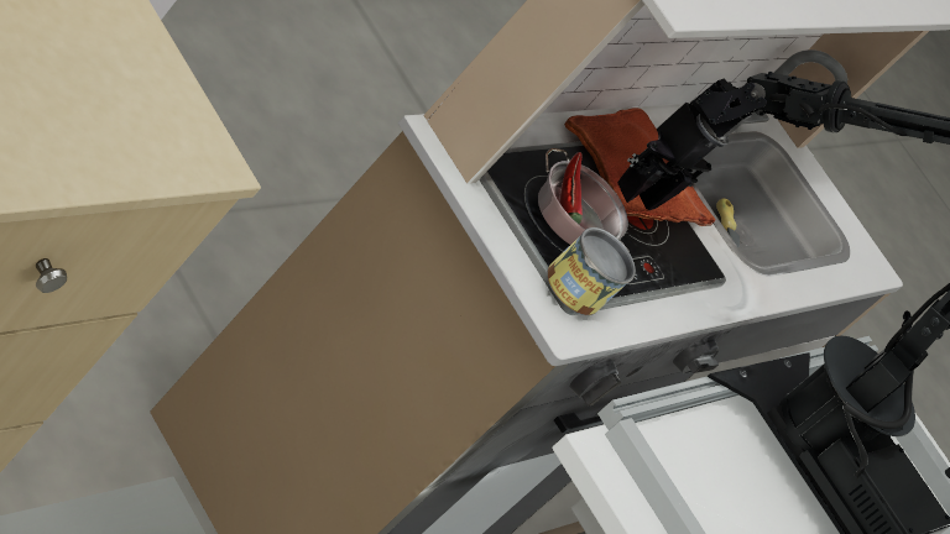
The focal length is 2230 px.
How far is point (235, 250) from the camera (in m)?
2.71
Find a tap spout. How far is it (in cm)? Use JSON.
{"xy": [789, 67], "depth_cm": 250.2}
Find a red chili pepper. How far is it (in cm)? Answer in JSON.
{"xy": [572, 190], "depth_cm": 217.4}
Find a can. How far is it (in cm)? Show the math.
Location: (563, 278)
Edges: (559, 255), (604, 303)
Size in pixels = √((604 − 559)² + (303 − 255)²) = 66 px
True size ≈ 6.2 cm
Depth = focal length × true size / size in pixels = 2230 × 6.2 / 66 = 209.5 cm
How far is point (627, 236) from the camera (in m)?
2.24
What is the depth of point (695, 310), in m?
2.25
